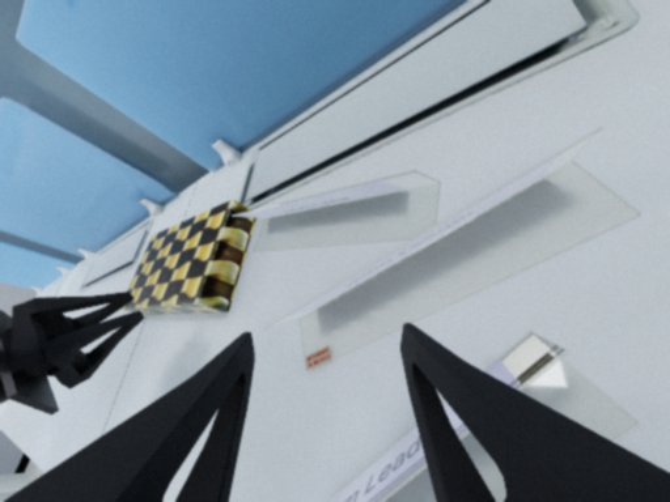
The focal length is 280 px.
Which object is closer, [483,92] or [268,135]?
[483,92]

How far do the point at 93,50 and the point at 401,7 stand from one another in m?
0.430

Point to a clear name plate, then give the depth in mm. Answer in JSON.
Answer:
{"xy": [412, 198], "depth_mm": 256}

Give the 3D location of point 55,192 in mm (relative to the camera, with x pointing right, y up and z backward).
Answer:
(-723, 151, -730)

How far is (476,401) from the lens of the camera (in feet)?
0.201

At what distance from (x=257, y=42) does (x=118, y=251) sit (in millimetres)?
784

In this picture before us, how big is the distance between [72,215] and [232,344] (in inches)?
41.02

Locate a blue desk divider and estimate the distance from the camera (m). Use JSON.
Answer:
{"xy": [76, 183], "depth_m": 0.689}

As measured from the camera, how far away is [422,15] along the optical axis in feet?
1.116

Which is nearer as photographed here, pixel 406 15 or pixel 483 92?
pixel 483 92

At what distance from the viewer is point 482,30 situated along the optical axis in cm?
29.0

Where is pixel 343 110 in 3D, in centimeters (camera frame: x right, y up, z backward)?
(1.2, 19.6, -39.2)

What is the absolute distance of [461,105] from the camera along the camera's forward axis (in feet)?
0.873

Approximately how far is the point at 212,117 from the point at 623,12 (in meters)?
0.513

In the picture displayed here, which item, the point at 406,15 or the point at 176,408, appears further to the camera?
the point at 406,15

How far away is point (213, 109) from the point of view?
47.6 cm

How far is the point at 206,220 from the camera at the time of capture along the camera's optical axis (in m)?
0.424

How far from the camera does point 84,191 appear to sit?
716mm

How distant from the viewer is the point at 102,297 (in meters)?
0.304
